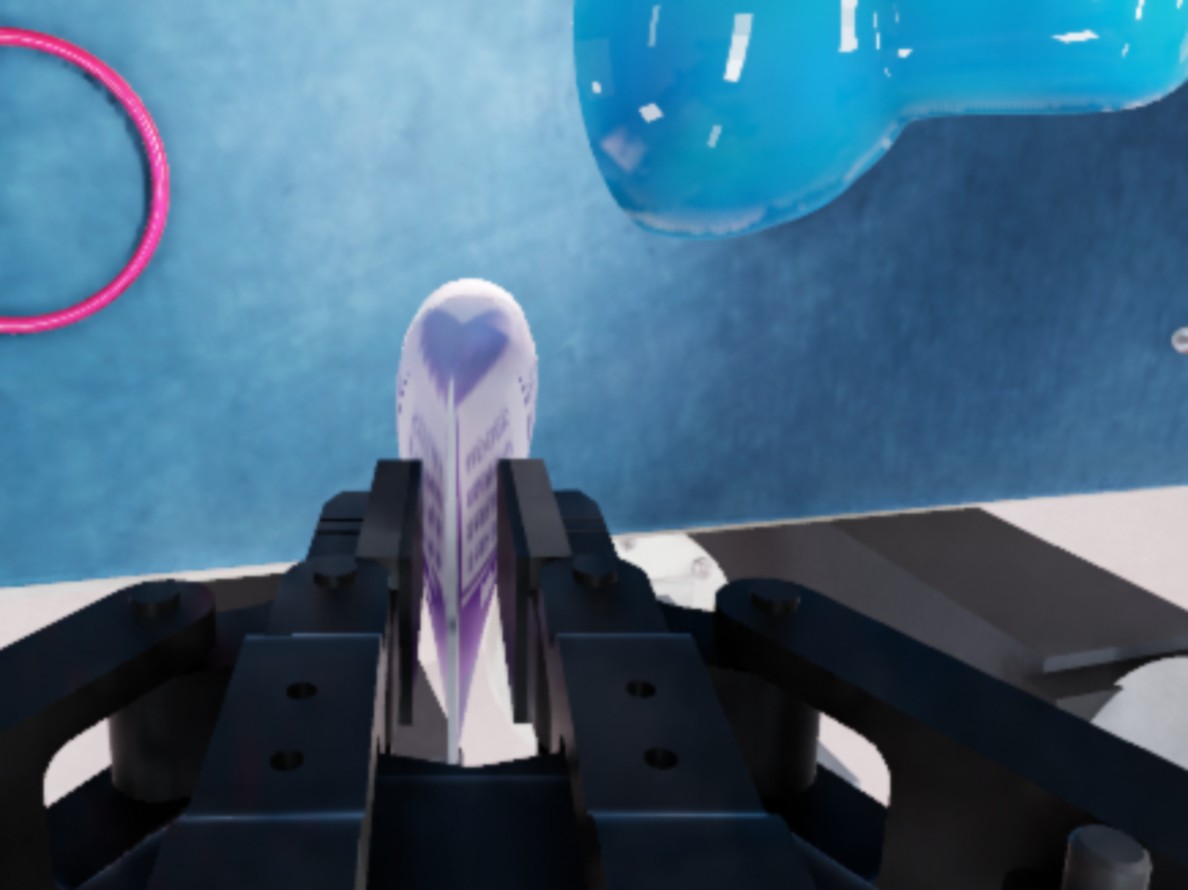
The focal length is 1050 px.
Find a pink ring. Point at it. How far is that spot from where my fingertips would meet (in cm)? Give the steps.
Where the fingertips would meet: at (460, 539), depth ≈ 15.4 cm
Pink ring: at (157, 206), depth ≈ 42.4 cm
Forward = object depth − fingertip depth = 42.4 − 15.4 = 27.0 cm
Right of the fingertips ≈ -12.3 cm
Down from the fingertips ≈ -8.5 cm
Straight-line distance = √(forward² + right² + down²) = √(27.0² + (-12.3)² + (-8.5)²) = 30.9 cm
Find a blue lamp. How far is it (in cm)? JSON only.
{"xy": [1099, 1], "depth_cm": 21.6}
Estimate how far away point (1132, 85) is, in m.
0.224
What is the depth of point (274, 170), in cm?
43.9
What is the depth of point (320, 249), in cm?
45.2
